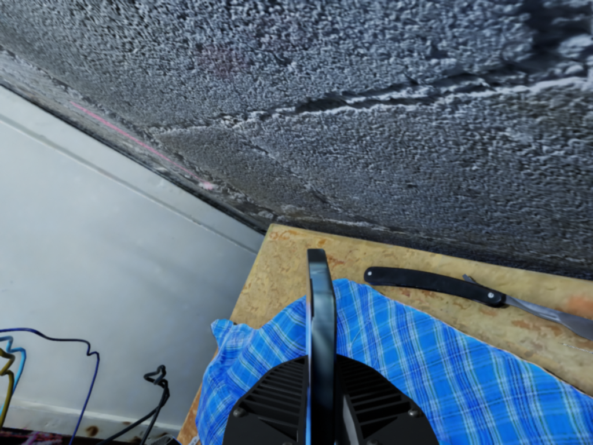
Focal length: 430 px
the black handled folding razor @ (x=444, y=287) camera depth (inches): 15
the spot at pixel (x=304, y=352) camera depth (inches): 17
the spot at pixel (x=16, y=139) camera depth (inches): 22
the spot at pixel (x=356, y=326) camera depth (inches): 17
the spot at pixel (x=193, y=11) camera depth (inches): 8
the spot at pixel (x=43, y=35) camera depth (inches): 12
